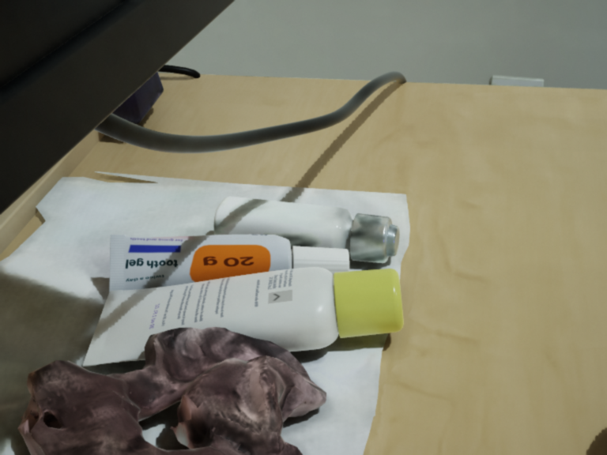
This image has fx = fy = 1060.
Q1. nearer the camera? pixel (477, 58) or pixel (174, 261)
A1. Pixel (174, 261).

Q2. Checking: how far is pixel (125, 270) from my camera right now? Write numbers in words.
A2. Four hundred thirty-five millimetres.

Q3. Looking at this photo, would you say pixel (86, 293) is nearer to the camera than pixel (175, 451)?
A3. No.

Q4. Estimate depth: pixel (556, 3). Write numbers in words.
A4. One thousand three hundred seventy-two millimetres.

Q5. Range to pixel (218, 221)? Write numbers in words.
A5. Four hundred fifty-nine millimetres.

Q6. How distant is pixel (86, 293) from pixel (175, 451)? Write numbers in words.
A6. One hundred thirty-eight millimetres.

